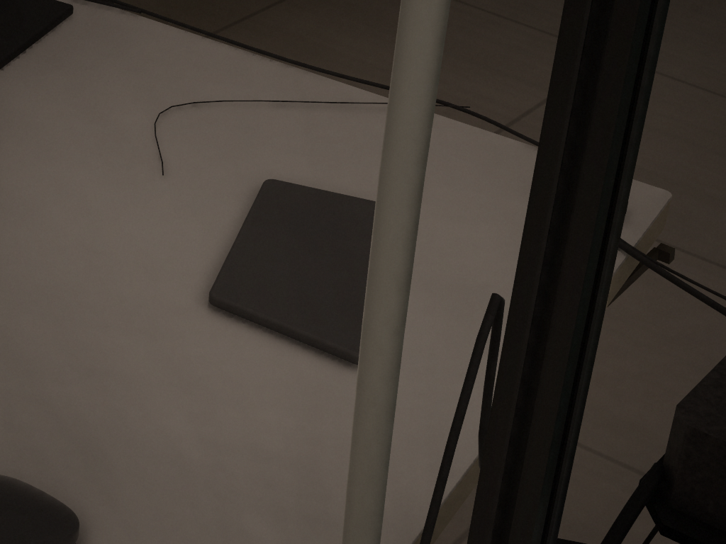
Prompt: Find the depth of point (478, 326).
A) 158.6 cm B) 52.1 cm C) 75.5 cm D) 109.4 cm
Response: D

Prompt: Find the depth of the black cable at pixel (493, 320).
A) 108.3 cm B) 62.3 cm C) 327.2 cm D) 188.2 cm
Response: B

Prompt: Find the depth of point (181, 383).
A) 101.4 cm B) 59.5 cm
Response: A

